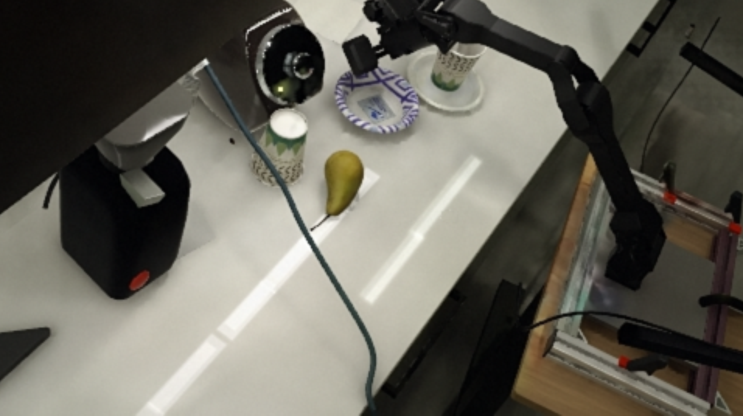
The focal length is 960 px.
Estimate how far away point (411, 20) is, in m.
1.573
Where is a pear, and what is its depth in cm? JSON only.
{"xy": [341, 177], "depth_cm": 154.5}
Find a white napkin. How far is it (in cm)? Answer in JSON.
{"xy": [333, 8], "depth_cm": 185.7}
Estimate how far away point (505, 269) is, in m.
2.672
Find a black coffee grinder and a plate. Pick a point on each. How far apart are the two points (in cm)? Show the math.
Black coffee grinder: pixel (103, 224), depth ≈ 124.1 cm
Plate: pixel (397, 101), depth ≈ 174.5 cm
Difference in the image plane ≈ 40.2 cm
Depth difference = 174.5 − 124.1 = 50.4 cm
Straight-line distance = √(difference in the image plane² + depth difference²) = √(40.2² + 50.4²) = 64.5 cm
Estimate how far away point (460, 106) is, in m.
1.782
